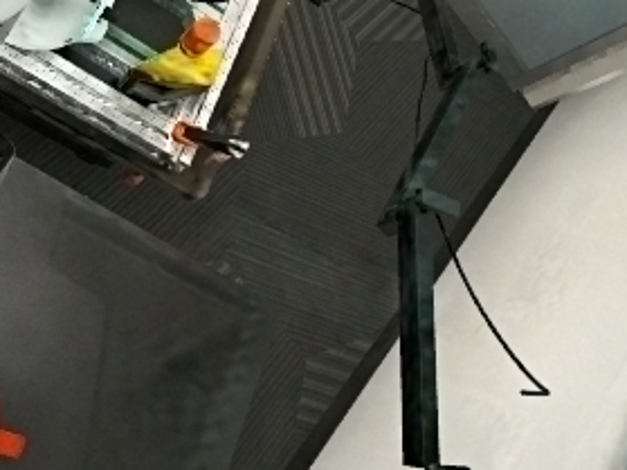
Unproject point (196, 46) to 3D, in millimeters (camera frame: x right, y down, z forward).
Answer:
(-132, -210, 717)

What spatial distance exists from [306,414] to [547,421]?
697mm

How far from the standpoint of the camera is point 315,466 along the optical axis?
1.639 metres

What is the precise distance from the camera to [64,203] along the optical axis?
2.262ft

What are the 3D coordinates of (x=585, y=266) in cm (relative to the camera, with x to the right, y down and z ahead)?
(60.9, 6.8, 161.2)

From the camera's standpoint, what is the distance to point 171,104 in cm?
78.9

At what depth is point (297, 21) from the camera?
208.5cm

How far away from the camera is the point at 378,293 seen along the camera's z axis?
2041 millimetres

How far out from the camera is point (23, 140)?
58.86 inches

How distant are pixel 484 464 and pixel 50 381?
2.964 ft

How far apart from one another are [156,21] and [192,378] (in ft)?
1.492

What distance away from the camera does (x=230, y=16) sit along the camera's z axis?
0.860m

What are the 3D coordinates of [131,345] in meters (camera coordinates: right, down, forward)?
(-0.199, 0.118, 0.705)

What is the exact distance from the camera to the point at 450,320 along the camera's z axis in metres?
1.800

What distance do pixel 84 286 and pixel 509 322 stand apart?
1.170 m

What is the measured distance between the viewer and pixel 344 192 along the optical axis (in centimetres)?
204.8
